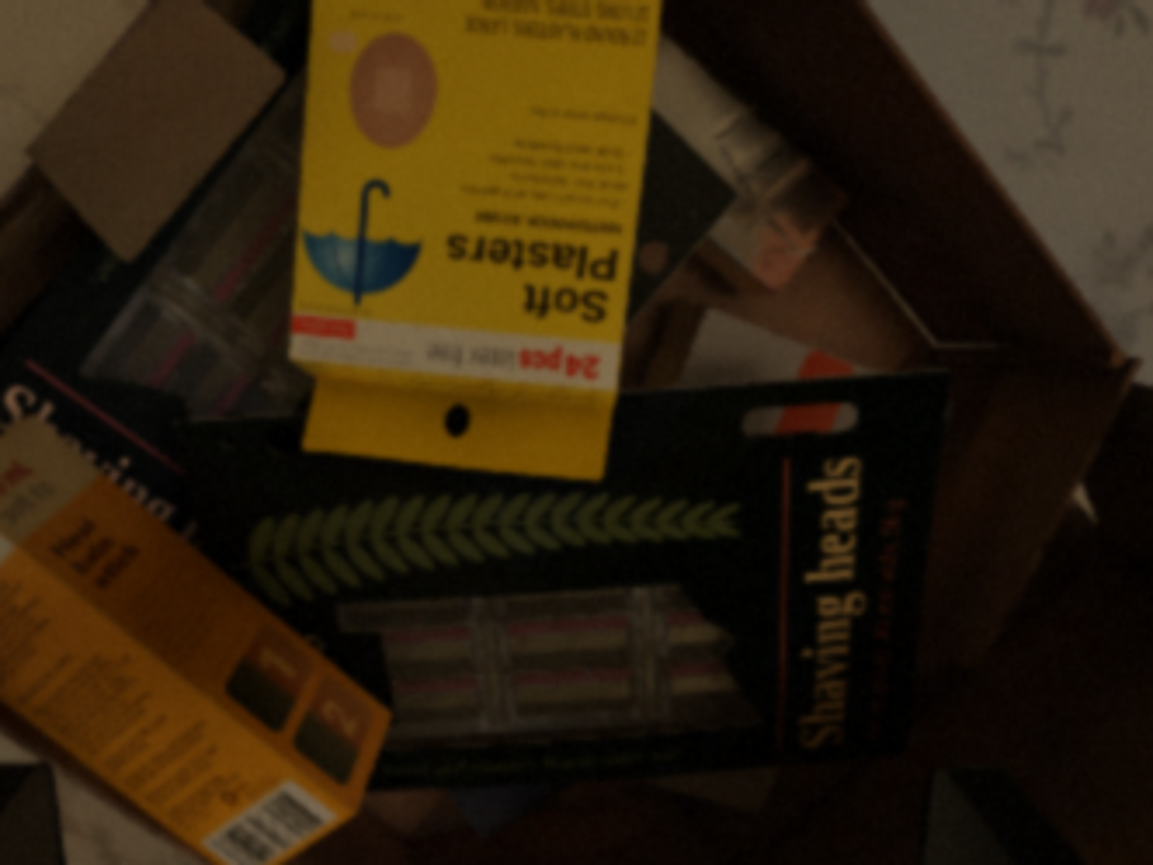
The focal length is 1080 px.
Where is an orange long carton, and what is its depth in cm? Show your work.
Pixel: (43, 561)
Edges: (65, 746), (208, 563)
Size in pixels = √((208 − 65)² + (746 − 563)²) = 232 px
Real size ≈ 6.1 cm
Depth = focal length × real size / size in pixels = 1080 × 6.1 / 232 = 28.4 cm
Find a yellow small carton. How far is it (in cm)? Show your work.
Pixel: (418, 192)
Edges: (298, 210), (635, 241)
Size in pixels = √((635 − 298)² + (241 − 210)²) = 338 px
Real size ≈ 7.9 cm
Depth = focal length × real size / size in pixels = 1080 × 7.9 / 338 = 25.2 cm
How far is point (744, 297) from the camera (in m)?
0.380
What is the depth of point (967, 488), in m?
0.358
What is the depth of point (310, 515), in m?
0.298
